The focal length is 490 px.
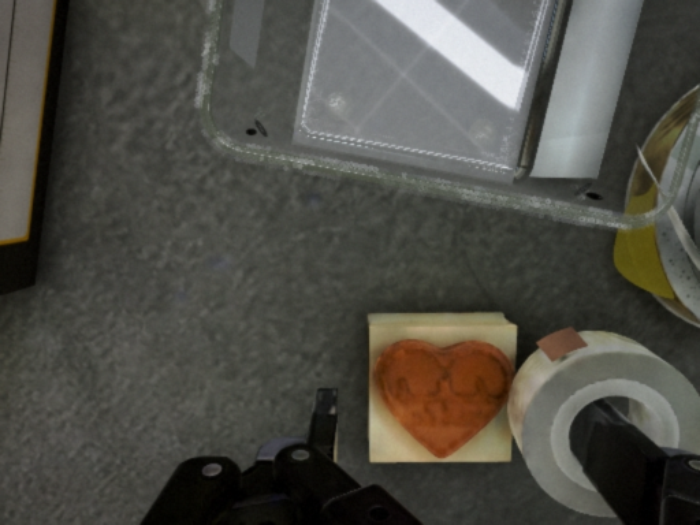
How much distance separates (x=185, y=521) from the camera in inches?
3.43

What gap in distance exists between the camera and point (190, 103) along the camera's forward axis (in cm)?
17.3

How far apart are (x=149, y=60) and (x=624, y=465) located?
19.1 centimetres

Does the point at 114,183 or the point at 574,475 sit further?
the point at 114,183

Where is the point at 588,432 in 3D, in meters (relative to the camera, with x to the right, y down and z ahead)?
(0.070, 0.050, 0.144)

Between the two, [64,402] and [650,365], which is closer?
[650,365]

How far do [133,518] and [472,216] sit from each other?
183 mm

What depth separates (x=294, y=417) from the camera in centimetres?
19.3

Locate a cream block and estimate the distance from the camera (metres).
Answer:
[453,383], 0.167 metres

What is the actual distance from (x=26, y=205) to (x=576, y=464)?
0.198 m

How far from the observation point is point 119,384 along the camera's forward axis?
7.50 inches

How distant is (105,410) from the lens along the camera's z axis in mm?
193

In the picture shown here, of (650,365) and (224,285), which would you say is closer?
(650,365)

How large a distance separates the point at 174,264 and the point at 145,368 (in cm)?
4.2

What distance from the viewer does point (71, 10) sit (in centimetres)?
16.7

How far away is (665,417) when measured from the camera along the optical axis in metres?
0.142

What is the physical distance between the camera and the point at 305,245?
0.182 meters

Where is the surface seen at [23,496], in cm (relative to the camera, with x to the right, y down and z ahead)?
(-13.3, 9.6, 19.9)
